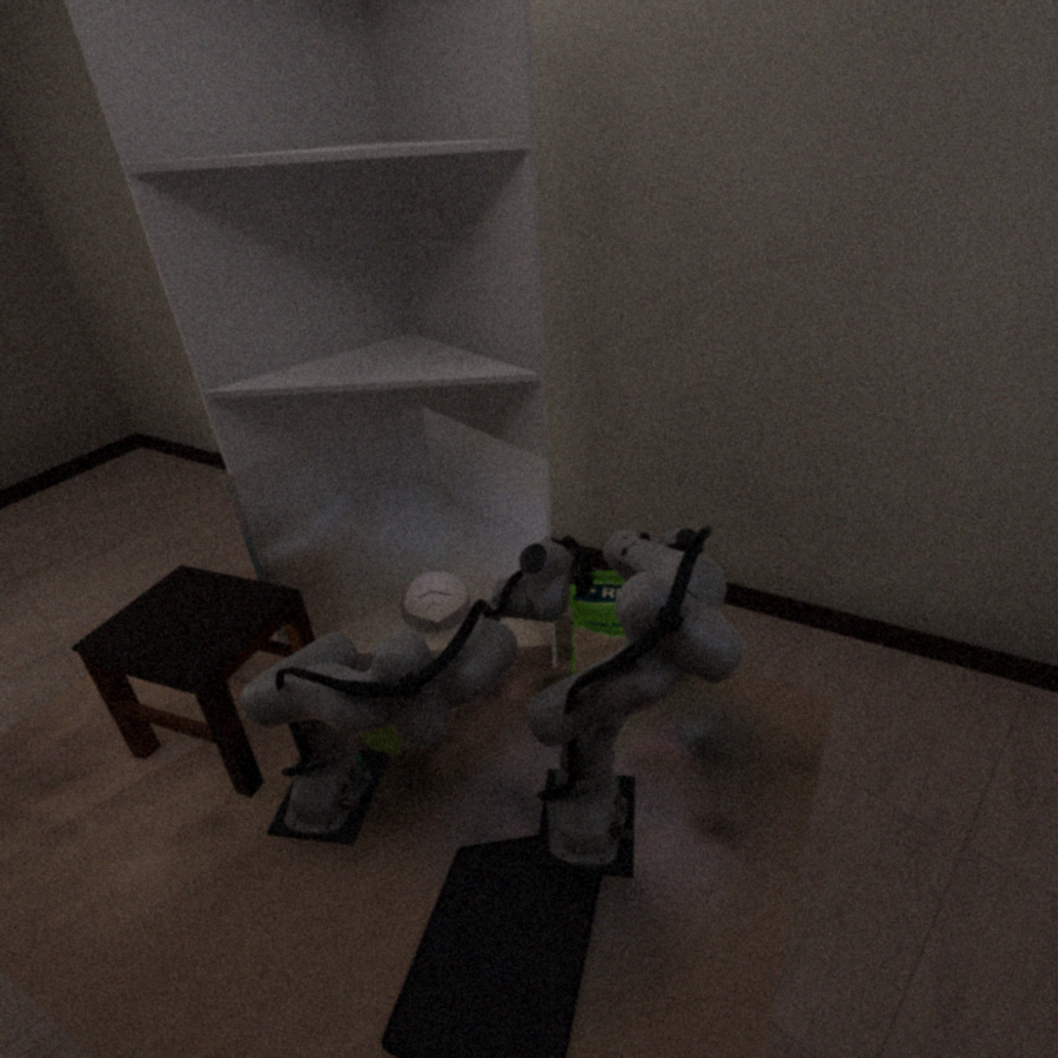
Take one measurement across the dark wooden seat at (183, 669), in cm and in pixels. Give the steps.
True size ≈ 52.9 cm
Endpoints: (156, 749), (218, 573)
Size in pixels = sqrt((218 - 156)^2 + (749 - 573)^2) = 187 px
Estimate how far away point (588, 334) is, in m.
1.94
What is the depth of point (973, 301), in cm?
145.2
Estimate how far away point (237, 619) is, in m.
1.61
